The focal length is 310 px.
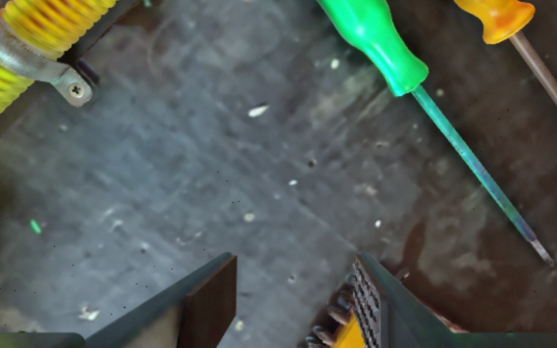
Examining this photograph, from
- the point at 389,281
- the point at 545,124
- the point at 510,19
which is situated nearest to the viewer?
the point at 389,281

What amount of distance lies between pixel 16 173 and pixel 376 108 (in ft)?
0.610

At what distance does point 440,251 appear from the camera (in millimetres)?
182

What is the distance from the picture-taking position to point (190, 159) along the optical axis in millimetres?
170

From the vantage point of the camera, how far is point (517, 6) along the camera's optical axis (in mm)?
134

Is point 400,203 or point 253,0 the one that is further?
point 400,203

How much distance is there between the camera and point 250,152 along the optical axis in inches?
6.67

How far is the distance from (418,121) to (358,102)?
1.42 inches

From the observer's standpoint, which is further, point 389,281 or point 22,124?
point 22,124

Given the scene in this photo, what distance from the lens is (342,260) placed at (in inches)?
7.19

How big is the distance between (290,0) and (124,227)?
147 mm

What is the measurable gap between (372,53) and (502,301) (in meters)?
0.177

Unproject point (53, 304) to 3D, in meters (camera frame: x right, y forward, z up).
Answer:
(-0.119, 0.186, -0.069)

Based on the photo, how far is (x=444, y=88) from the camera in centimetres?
16.2

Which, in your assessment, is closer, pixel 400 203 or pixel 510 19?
pixel 510 19

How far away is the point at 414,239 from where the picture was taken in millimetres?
180

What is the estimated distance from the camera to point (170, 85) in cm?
16.3

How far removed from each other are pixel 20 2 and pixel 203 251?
0.441ft

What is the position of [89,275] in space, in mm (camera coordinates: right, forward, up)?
(-99, 183, -54)

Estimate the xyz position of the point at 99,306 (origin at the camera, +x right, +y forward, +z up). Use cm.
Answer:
(-9.6, 18.7, -7.2)

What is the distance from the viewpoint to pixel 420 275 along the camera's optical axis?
0.185m

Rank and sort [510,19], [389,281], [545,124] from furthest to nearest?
[545,124], [510,19], [389,281]

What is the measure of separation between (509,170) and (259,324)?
0.572 ft
